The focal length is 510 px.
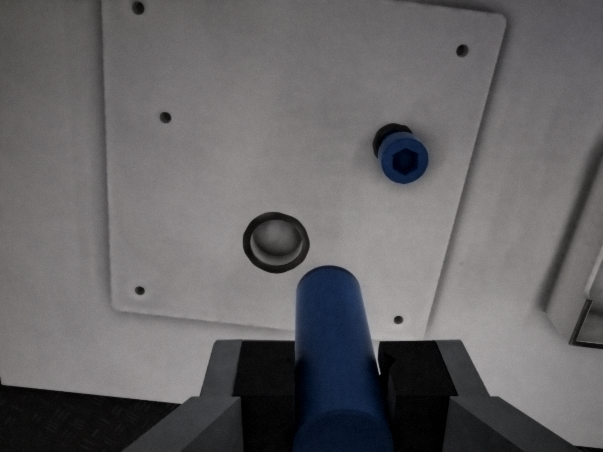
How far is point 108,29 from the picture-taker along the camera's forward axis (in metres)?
0.141

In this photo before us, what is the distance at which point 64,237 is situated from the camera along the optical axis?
0.578 feet

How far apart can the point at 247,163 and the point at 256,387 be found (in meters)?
0.089

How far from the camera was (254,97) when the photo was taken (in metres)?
0.148

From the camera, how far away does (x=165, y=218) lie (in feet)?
0.536

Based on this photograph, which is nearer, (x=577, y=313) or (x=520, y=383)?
(x=577, y=313)

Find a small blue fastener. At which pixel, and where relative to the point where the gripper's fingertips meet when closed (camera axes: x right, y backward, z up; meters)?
(410, 163), offset (0.023, -0.042, 0.044)

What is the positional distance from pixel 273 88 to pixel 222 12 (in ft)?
0.080

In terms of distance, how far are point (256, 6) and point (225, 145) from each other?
40 millimetres

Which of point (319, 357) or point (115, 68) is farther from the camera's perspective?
point (115, 68)

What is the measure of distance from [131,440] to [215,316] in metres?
0.090

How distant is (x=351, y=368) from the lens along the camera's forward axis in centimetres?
8.6

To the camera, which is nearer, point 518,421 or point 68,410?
point 518,421

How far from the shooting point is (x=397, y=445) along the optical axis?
81mm

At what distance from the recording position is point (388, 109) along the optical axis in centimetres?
14.8

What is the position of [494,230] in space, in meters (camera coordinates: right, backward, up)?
(0.066, -0.173, -0.001)

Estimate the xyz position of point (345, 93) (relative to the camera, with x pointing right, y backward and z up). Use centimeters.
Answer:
(1.3, -14.7, 3.8)

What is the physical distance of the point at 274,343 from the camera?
90 mm
